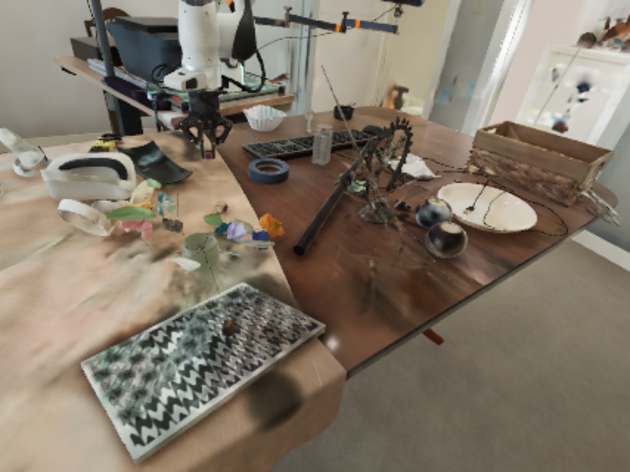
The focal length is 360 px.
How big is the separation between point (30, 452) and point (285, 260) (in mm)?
439

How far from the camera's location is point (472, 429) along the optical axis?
1.252m

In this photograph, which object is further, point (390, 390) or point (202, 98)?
point (390, 390)

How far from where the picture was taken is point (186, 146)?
3.536ft

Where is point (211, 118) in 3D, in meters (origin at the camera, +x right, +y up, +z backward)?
(-0.259, 0.292, -0.886)

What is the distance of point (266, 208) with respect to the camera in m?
0.833

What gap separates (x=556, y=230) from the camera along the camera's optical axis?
0.868m

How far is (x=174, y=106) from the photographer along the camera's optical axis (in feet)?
4.152

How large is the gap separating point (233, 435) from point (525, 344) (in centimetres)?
156.6

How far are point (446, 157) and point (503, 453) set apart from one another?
0.980 metres

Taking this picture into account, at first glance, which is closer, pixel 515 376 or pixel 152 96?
pixel 152 96

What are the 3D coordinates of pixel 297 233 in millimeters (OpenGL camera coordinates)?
(-39, 5, -760)

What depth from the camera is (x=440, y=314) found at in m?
0.606

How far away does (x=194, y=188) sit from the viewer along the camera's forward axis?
0.870m

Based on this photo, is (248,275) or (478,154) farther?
(478,154)

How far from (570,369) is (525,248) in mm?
1050

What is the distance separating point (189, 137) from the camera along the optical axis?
901mm

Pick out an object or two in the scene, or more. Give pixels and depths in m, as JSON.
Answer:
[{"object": "shiny dark sphere", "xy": [433, 210], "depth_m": 0.788}, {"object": "white vr headset", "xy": [71, 176], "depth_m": 0.657}, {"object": "spiky dark sculpture", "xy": [379, 157], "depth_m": 0.757}, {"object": "flat patterned slab", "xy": [160, 401], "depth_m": 0.413}, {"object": "wicker wooden crate", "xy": [568, 182], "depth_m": 0.952}, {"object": "white vr controller", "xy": [15, 142], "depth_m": 0.790}]
